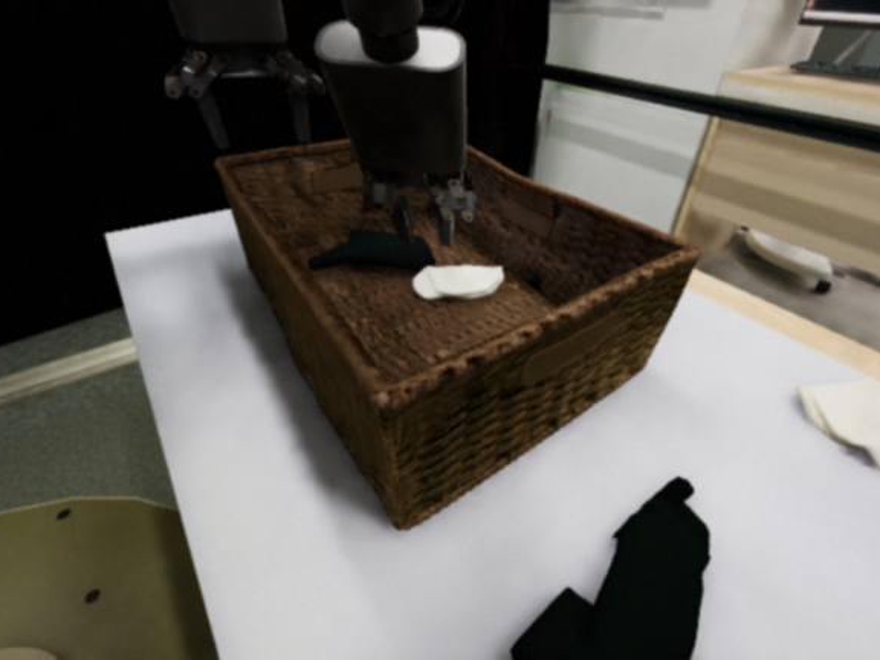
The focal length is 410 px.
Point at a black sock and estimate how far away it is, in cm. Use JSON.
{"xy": [367, 243], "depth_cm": 49.1}
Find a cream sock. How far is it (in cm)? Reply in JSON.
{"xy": [833, 407], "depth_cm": 33.7}
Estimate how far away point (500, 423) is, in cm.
26.3
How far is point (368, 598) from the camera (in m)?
0.224
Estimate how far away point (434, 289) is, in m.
0.432
